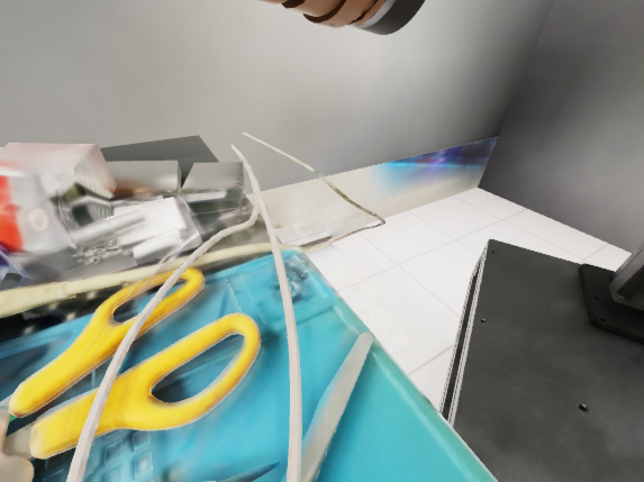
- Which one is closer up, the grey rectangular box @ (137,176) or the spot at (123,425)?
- the spot at (123,425)
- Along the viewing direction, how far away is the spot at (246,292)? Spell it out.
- five inches
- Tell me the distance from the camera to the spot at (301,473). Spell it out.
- three inches
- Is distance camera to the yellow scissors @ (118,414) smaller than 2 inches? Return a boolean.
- false
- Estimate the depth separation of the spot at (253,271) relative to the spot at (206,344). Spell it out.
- two inches
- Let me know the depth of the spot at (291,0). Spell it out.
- nine inches
